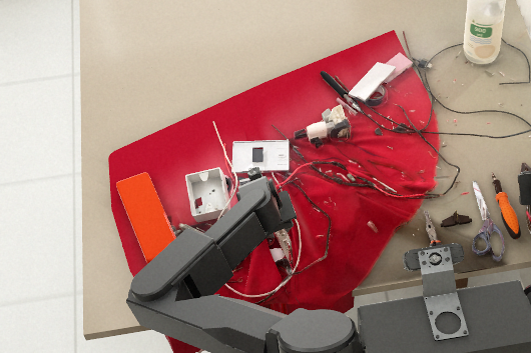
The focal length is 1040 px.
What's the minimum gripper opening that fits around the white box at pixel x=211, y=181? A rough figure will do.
9 cm.

